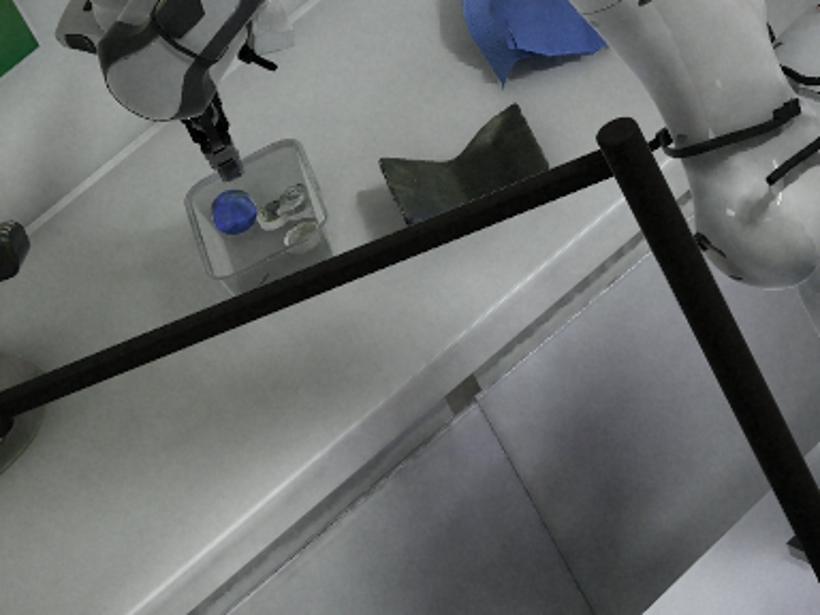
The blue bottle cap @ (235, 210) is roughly 0.04 metres across.
